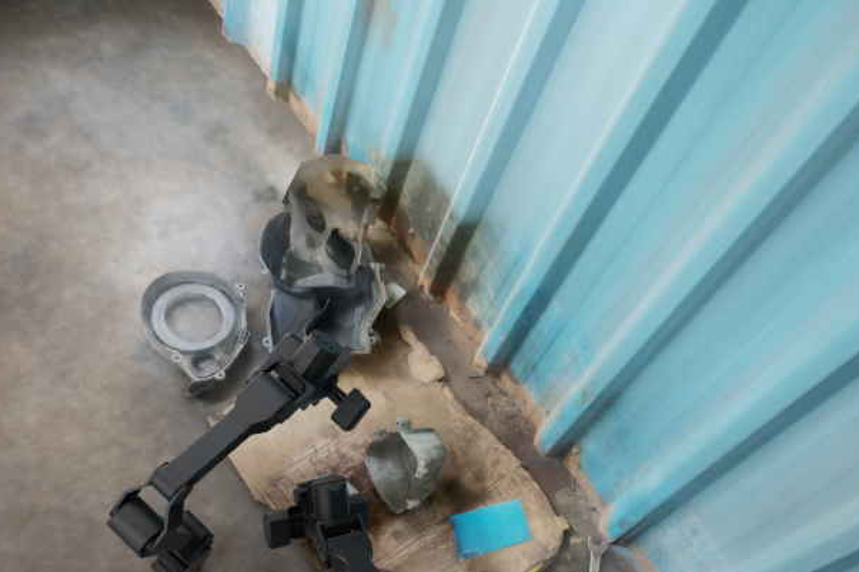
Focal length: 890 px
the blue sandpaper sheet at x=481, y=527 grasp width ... 0.1 m
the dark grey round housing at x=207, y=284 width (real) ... 0.2 m
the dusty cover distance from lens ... 2.0 m
